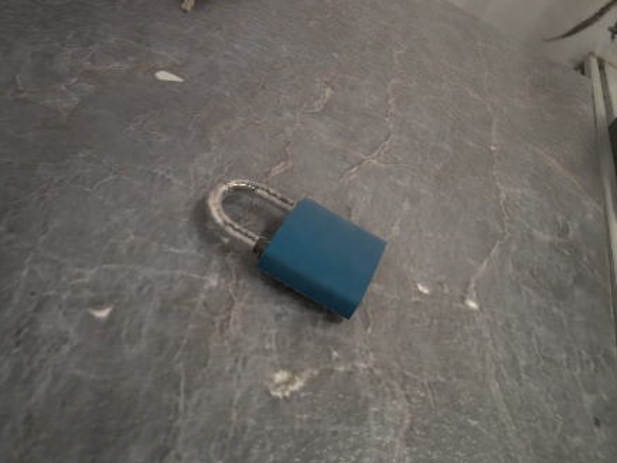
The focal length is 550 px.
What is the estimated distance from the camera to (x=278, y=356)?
0.160m

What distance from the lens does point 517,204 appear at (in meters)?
0.290

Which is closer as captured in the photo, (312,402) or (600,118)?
(312,402)

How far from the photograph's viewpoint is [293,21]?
0.361 meters

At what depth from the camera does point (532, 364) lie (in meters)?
0.200

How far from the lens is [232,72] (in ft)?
0.908

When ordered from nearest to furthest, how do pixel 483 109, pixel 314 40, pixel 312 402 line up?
pixel 312 402
pixel 314 40
pixel 483 109

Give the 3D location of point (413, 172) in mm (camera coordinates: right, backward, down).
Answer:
(52, -273, -29)

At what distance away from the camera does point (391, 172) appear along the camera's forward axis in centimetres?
26.4

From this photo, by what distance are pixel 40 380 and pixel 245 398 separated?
4.9 cm

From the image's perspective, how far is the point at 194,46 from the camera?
11.12 inches

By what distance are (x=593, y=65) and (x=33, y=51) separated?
58.2 centimetres

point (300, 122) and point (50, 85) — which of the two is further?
point (300, 122)

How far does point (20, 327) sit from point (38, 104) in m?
0.099

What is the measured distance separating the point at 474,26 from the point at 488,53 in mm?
68

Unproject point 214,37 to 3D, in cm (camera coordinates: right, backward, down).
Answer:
(-5.1, -29.9, -10.5)

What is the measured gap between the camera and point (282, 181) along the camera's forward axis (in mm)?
224
